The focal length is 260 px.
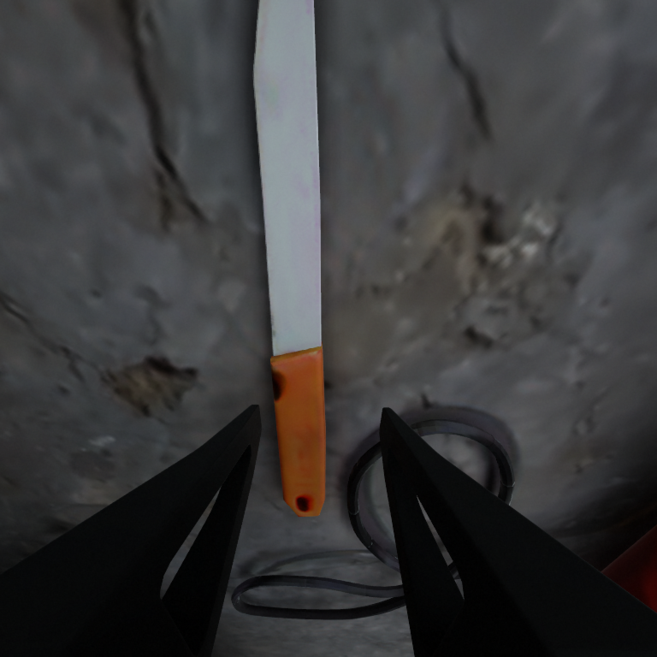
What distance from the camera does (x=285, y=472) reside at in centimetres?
12.7

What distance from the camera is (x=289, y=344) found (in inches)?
3.92

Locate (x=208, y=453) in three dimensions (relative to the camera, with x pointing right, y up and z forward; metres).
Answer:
(-0.031, -0.033, 0.068)

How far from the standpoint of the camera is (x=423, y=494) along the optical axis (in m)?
0.064

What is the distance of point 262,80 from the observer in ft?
0.215

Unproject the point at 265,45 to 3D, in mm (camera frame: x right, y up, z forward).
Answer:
(-15, 67, 62)

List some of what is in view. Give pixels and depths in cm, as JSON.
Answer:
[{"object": "black cord", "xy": [390, 605], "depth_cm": 18.1}, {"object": "orange handled knife", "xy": [288, 56], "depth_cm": 6.3}]

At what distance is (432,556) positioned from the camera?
0.251 feet

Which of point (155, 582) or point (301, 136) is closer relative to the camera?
point (155, 582)

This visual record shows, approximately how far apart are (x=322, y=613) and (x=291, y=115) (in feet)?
0.994

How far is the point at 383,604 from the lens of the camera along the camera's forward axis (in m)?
0.185

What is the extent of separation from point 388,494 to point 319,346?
0.190 feet

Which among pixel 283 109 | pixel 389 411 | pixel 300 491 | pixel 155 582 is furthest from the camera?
pixel 300 491

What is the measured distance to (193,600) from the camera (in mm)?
69

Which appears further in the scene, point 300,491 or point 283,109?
point 300,491

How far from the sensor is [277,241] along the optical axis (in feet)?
0.273

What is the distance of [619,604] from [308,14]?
12.0 cm

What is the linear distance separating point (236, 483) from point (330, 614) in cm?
20.1
